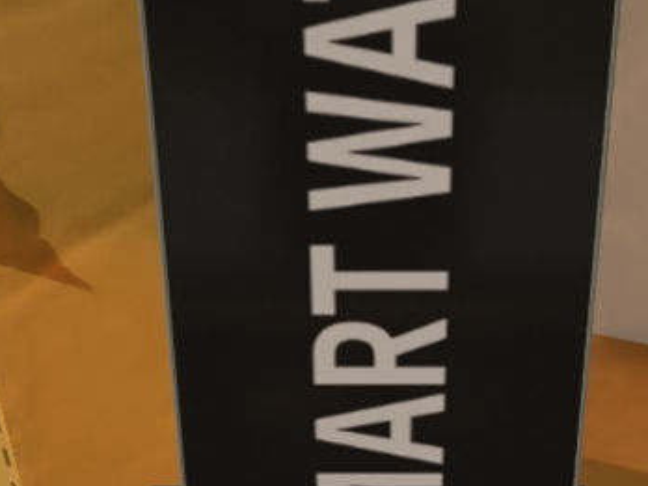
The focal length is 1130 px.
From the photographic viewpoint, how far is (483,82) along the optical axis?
7.0cm

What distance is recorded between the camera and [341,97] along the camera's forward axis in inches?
2.78

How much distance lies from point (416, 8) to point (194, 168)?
17 millimetres

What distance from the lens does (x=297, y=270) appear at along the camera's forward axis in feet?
0.246

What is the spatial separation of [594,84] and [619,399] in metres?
0.141

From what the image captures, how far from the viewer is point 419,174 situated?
72 millimetres

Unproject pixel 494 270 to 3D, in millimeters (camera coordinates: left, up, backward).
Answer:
(-11, -2, -74)

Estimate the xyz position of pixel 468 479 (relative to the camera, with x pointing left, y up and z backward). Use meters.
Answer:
(-0.010, -0.017, -0.081)

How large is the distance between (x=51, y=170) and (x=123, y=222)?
0.052 feet

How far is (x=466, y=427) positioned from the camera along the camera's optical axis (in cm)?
7.9

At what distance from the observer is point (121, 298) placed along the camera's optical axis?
6.71 inches

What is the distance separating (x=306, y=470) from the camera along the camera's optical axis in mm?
81

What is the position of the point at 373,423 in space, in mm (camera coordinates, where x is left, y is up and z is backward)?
(-4, -13, -79)

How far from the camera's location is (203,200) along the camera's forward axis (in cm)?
7.4

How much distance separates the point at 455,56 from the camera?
0.069m
